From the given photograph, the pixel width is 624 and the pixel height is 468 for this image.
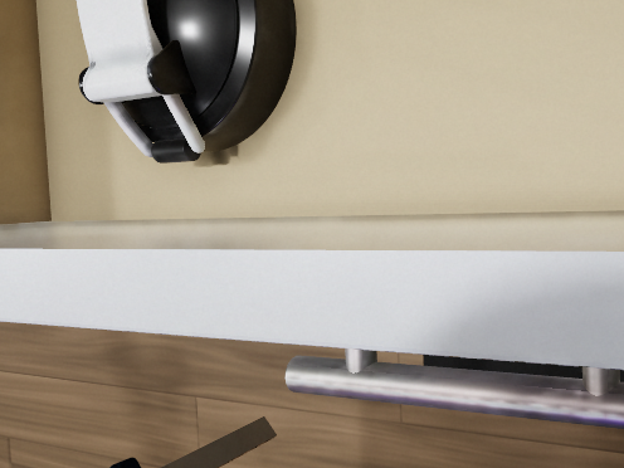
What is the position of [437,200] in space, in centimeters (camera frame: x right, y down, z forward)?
(4.6, -1.2, 26.3)

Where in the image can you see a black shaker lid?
(157, 45)

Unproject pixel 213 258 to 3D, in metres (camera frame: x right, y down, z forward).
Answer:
(-0.020, 0.005, 0.159)

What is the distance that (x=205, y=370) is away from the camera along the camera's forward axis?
1.433 metres

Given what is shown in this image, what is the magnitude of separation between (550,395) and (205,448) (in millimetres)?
331

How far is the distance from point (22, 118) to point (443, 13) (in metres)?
0.225

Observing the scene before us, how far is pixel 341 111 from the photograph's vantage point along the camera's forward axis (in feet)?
0.935

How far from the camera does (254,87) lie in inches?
11.42

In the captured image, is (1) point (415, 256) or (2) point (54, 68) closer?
(1) point (415, 256)

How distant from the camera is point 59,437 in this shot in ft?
5.616

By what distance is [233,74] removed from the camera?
286 mm

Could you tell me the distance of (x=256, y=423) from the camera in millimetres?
516

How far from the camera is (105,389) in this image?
1610mm

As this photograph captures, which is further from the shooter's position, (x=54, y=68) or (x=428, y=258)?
(x=54, y=68)

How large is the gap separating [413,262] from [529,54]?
137mm

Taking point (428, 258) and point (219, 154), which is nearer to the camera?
point (428, 258)

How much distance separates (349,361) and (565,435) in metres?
0.896

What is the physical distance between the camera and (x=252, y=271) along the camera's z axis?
15.3 centimetres
